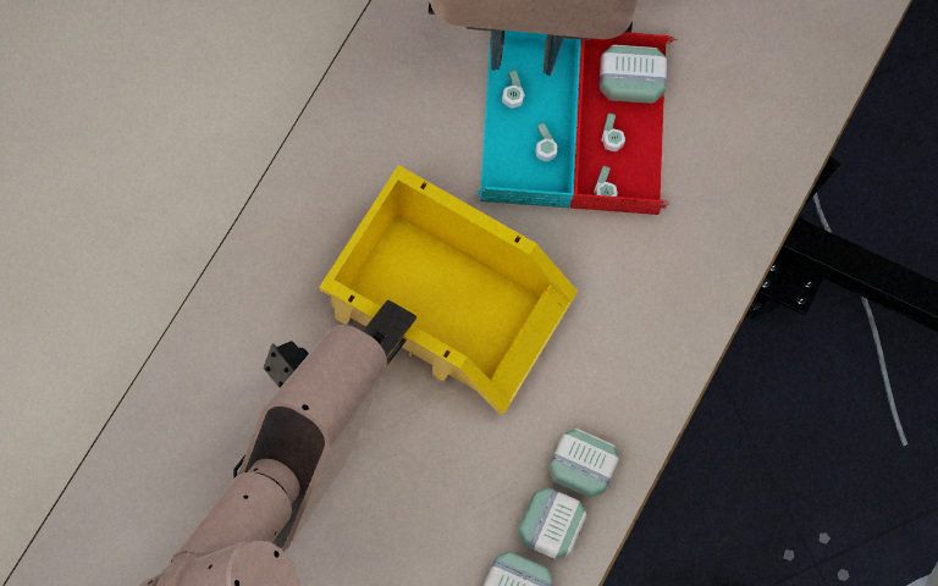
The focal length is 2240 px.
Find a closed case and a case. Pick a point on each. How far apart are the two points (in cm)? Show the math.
Closed case: pixel (589, 453), depth ≈ 170.8 cm
Case: pixel (650, 71), depth ≈ 180.4 cm
Difference across the image ≈ 30.6 cm
Depth difference = 180.4 − 170.8 = 9.6 cm
Distance = √(difference across the image² + depth difference²) = √(30.6² + 9.6²) = 32.1 cm
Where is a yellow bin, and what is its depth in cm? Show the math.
Position in the image: (484, 333)
Edges: (354, 233), (545, 345)
Size in the image = √((545 − 354)² + (345 − 233)²) = 221 px
True size ≈ 17.2 cm
Distance = focal length × true size / size in the image = 2240 × 17.2 / 221 = 174.3 cm
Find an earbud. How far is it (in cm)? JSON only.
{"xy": [613, 142], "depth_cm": 179.3}
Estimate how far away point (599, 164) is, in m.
1.801
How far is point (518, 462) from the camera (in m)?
1.726
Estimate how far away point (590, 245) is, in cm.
178.2
